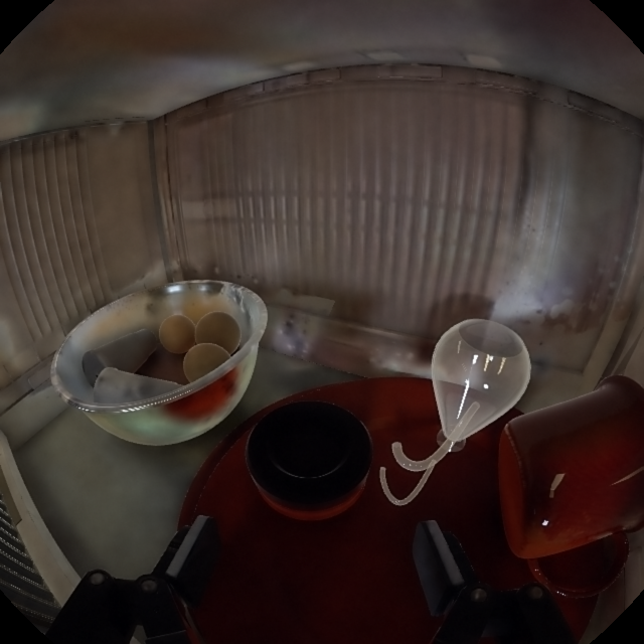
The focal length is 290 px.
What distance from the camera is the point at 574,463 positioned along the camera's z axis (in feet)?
0.238

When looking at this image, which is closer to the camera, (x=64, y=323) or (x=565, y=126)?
(x=565, y=126)

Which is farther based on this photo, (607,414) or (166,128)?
(166,128)

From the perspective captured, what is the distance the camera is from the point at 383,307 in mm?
226

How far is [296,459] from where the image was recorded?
0.442 ft

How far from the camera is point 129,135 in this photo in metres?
0.208

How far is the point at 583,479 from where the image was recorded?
6.7 centimetres

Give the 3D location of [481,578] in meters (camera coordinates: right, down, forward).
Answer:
(0.087, 0.139, 0.095)

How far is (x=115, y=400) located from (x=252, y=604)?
14.4 centimetres

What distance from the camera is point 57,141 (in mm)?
143

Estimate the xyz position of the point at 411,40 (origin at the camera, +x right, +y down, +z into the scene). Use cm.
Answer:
(4.8, -15.0, 9.6)

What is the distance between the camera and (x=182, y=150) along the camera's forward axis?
232 millimetres

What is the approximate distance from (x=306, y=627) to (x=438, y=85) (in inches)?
12.30

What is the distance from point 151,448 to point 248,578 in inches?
5.06

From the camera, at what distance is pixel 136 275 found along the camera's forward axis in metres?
0.273

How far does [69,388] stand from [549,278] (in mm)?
355

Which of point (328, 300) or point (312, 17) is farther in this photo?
point (328, 300)
